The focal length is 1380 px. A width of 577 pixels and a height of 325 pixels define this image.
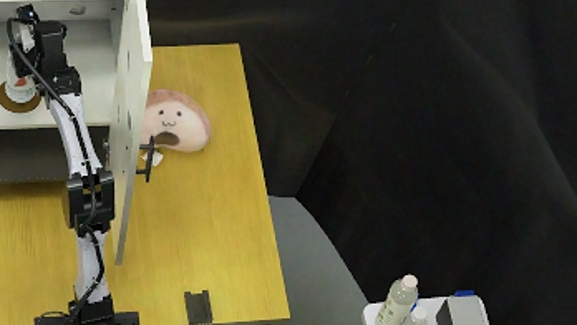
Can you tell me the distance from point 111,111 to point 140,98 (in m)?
0.49

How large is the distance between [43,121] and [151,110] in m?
0.37

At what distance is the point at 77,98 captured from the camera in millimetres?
2647

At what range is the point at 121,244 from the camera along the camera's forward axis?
2997 millimetres

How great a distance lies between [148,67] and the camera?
2.45m

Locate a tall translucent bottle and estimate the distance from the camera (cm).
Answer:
[398, 297], 307.2 cm

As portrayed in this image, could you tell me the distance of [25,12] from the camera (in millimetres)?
2753

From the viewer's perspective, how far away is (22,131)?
3221 millimetres

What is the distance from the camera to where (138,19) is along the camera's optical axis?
2488mm

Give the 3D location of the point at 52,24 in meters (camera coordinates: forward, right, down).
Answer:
(2.706, -0.468, -0.274)

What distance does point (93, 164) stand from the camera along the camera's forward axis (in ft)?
8.51

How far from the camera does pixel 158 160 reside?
11.131 feet

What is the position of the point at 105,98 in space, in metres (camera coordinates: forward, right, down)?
(3.072, -0.410, -0.143)

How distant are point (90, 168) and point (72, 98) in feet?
0.52
